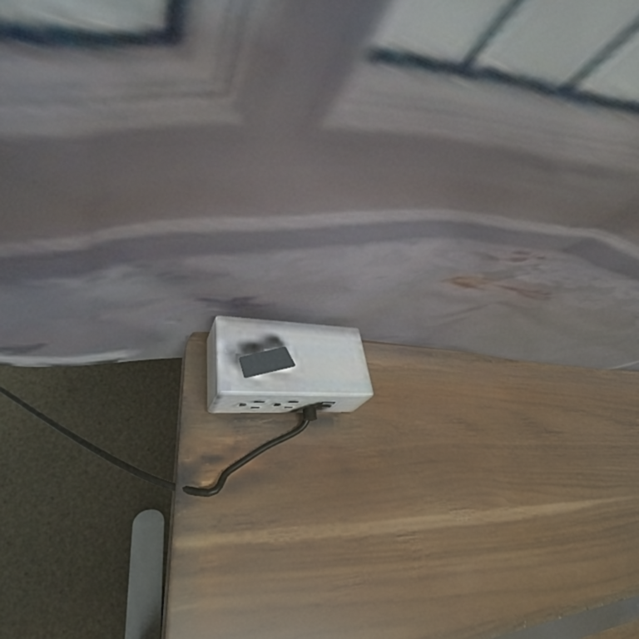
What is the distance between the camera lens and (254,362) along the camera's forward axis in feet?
1.089

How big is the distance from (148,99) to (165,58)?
2.1 centimetres

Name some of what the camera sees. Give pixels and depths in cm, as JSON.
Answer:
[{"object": "white power outlet box", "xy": [279, 363], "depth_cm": 34.1}]

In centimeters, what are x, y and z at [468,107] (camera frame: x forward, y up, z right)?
(21.5, 11.1, 7.9)

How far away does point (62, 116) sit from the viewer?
177 mm

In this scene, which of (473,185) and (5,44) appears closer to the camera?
(5,44)

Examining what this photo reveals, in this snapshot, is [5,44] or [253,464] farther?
[253,464]

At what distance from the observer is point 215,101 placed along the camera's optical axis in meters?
0.194

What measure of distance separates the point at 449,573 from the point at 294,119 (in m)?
0.380

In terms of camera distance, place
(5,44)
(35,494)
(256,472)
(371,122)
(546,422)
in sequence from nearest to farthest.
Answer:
(5,44) → (371,122) → (256,472) → (546,422) → (35,494)

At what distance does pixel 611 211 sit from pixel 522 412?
11.28 inches

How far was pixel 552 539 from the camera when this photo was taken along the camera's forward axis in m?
0.419

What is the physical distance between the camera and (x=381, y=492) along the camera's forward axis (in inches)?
14.59

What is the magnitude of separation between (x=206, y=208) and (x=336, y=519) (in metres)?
0.267

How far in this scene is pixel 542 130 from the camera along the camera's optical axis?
0.739ft

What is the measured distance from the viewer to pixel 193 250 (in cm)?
27.7

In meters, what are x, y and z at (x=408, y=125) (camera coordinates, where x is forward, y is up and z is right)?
(0.224, 0.106, 0.049)

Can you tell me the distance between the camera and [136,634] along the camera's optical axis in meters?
0.884
